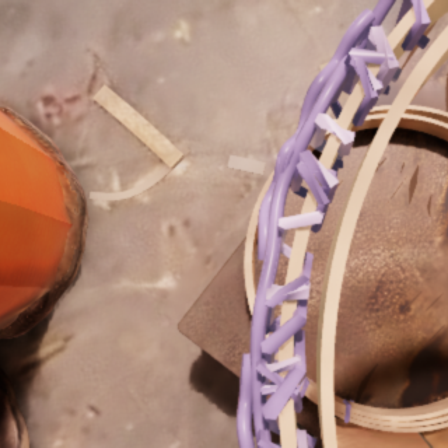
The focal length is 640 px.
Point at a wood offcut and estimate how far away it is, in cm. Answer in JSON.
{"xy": [132, 121], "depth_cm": 49.3}
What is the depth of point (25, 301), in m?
0.44
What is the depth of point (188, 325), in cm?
38.4
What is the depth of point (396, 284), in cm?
38.5
